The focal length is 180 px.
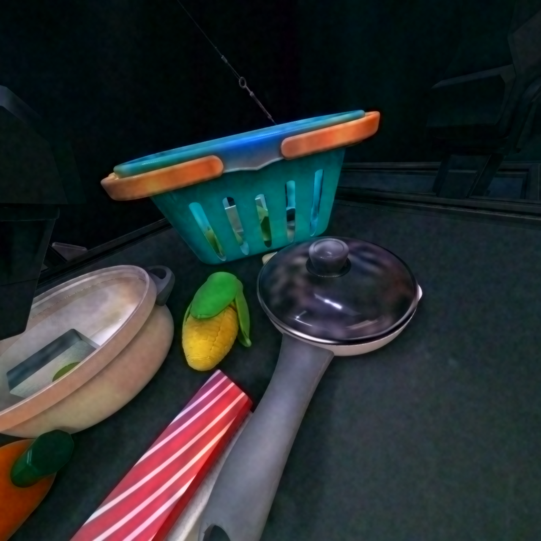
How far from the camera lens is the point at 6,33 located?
20.8 cm

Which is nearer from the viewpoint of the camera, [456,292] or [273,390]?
[273,390]

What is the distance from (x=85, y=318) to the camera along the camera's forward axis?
174 mm

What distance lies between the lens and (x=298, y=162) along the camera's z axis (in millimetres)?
169

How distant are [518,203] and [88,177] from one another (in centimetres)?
58.1

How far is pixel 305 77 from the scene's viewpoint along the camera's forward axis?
43.8 cm

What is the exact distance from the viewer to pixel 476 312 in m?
0.136

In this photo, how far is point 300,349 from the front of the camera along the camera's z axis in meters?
0.110

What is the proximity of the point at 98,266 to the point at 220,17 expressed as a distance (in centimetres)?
49.9

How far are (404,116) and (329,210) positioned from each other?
13.99 inches

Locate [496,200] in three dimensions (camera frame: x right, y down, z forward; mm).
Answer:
(274, -84, 219)

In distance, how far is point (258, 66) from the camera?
0.408 m

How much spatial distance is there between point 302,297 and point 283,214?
0.388ft

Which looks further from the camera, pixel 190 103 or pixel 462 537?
pixel 190 103

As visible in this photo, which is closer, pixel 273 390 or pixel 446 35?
pixel 273 390

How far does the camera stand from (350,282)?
4.77 inches

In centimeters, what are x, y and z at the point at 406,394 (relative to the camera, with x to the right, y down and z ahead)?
(8.0, 7.3, 10.7)
